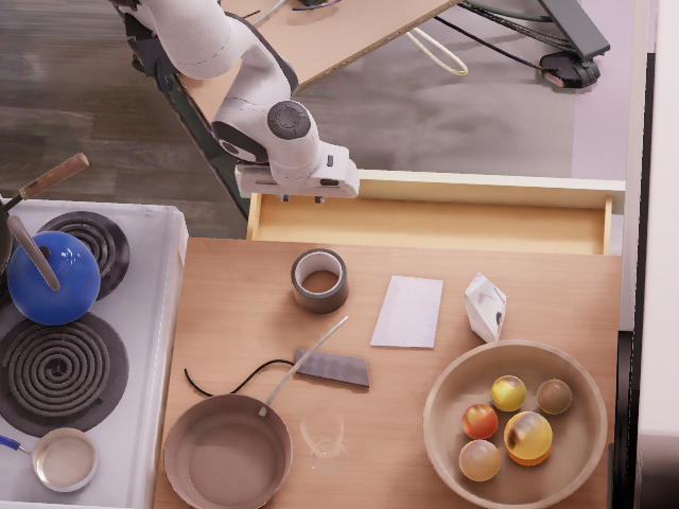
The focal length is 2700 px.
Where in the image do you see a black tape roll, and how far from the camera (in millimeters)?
(334, 262), 4484 millimeters

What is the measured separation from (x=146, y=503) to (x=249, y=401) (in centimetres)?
23.6

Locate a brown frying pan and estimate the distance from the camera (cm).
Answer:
(253, 453), 440.0 cm

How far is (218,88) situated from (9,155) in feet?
3.236

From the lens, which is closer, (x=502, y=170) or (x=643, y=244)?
(x=643, y=244)

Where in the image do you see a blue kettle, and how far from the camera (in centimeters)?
(47, 310), 442.4 centimeters

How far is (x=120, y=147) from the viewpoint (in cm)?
569.6

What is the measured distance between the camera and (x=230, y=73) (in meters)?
4.864

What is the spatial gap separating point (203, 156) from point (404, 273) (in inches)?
45.89

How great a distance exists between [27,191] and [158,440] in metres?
0.468

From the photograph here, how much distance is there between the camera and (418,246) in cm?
466.0

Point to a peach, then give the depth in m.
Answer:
(474,461), 4.242 m

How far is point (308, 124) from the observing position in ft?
14.327

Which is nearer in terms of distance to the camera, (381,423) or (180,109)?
(381,423)

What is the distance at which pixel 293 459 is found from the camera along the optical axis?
4395 mm

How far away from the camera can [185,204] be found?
562.7 cm

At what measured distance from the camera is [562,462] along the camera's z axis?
429.2cm

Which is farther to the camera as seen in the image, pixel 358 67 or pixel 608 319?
pixel 358 67

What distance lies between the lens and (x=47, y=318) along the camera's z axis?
444.4 cm

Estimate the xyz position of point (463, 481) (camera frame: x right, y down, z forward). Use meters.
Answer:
(0.197, 0.362, 4.290)

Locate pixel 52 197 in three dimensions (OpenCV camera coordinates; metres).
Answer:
(-0.602, -0.119, 5.658)

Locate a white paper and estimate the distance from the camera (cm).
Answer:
(413, 319), 448.1 cm

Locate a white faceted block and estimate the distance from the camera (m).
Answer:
[486, 302], 4.378 m
